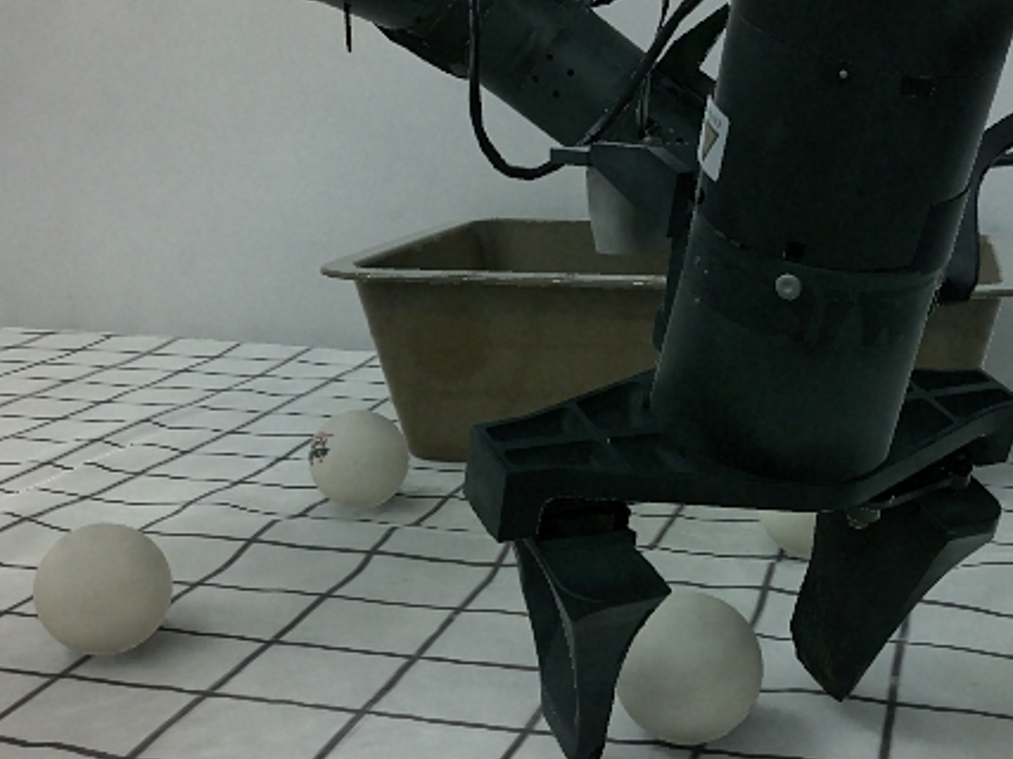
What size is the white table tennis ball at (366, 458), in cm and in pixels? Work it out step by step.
True size ≈ 4.0 cm
Endpoints: (309, 458), (409, 458)
Apparent size = 409 − 309 = 100 px
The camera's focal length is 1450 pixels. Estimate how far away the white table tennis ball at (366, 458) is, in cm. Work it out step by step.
Depth = focal length × true size ÷ apparent size = 1450 × 4.0 ÷ 100 = 58.0 cm
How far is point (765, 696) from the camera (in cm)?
41.5
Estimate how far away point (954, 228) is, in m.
0.302
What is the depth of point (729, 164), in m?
0.294
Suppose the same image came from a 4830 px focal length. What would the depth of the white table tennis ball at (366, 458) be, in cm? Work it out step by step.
Depth = focal length × true size ÷ apparent size = 4830 × 4.0 ÷ 100 = 193.2 cm
